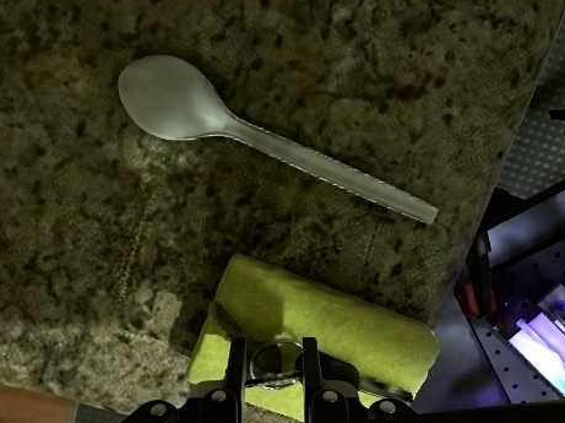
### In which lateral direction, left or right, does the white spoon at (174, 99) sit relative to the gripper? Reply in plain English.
Confirmed: left.

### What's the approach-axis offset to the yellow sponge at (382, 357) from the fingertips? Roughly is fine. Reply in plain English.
Close to 2 cm.

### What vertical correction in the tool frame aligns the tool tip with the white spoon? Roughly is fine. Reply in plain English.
Just 11 cm up.

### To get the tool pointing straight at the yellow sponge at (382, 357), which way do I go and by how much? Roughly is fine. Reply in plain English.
Move 5 cm right and 1 cm down to align with the yellow sponge at (382, 357).

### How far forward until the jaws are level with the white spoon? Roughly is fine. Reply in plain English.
Roughly 3 cm ahead of the tips.

